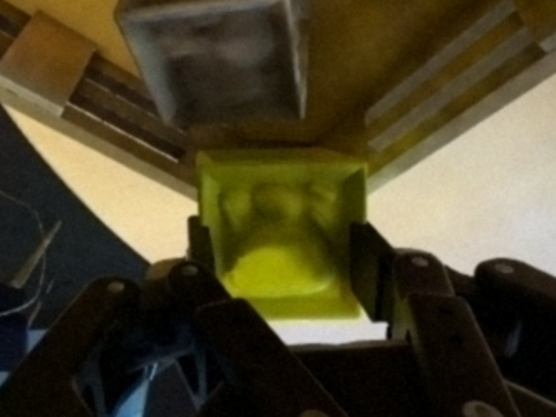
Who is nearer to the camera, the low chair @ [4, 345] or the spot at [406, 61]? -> the spot at [406, 61]
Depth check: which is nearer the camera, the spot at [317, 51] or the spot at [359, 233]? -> the spot at [359, 233]
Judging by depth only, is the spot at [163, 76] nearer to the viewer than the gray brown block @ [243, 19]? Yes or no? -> no
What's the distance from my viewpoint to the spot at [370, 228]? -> 158 millimeters
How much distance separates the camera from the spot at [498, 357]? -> 136 millimeters
